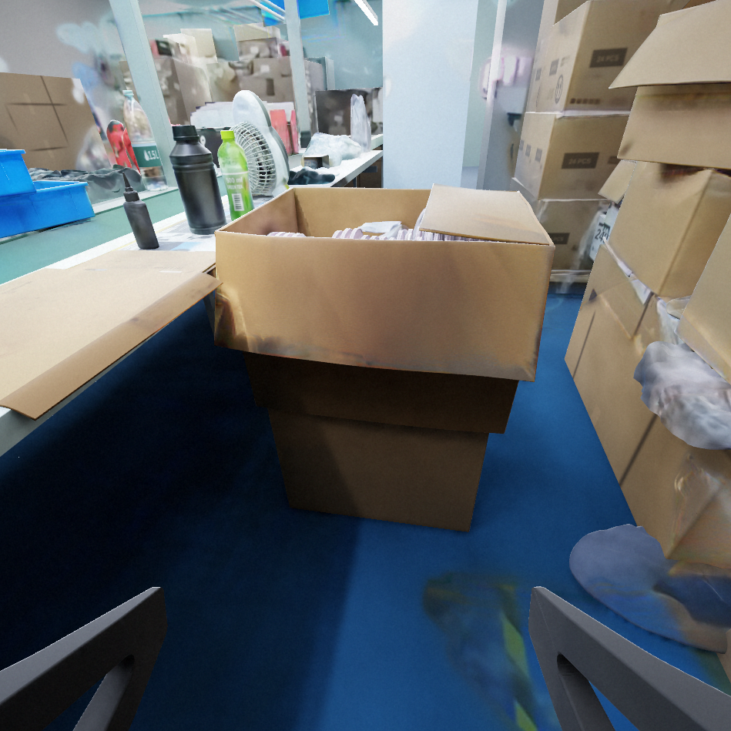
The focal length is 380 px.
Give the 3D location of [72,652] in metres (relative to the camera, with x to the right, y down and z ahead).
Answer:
(-0.055, 0.054, 0.071)

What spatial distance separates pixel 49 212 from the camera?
100.6cm

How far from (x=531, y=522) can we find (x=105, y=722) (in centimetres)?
122.1

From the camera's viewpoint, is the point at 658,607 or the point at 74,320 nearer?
the point at 74,320

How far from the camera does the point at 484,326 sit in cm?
62.2

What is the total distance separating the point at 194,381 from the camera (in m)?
1.753

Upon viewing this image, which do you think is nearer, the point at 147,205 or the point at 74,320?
the point at 74,320

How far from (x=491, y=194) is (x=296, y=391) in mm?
641

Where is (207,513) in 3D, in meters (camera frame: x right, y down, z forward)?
(-0.488, 0.455, 1.165)

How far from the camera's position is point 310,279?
2.178ft

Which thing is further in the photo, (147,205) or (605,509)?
(147,205)

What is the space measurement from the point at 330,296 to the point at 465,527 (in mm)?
791

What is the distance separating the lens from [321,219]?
105.6 centimetres

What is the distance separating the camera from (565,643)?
0.086m

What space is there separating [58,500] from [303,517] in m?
0.816

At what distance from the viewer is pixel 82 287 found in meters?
0.619

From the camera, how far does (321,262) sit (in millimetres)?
656
